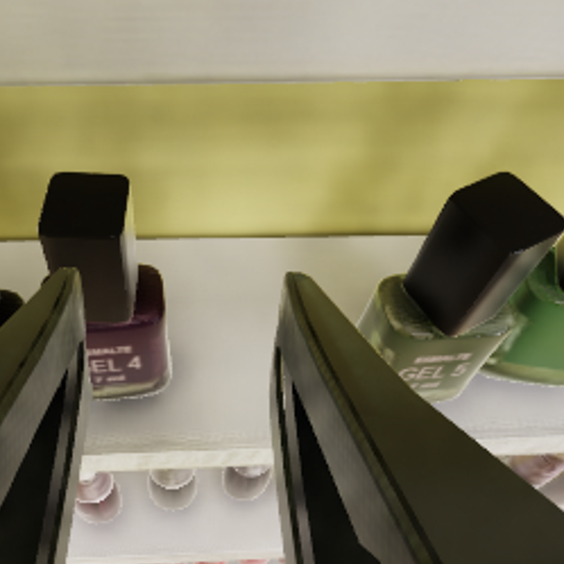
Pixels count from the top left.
**Question:** Estimate the camera's range to the square green bottle at (438, 293). In millimeters, please.
**Answer:** About 146 mm from the camera.

**Question:** What distance separates pixel (150, 293) from the camera in millimeters?
**Answer:** 146 mm from the camera.

**Question:** Pixel (150, 293) and the square green bottle at (438, 293): distance in millimeters?
**Answer:** That's roughly 68 mm.

**Question:** Tell me if pixel (399, 327) is farther away than pixel (338, 388). True or false?
**Answer:** True.

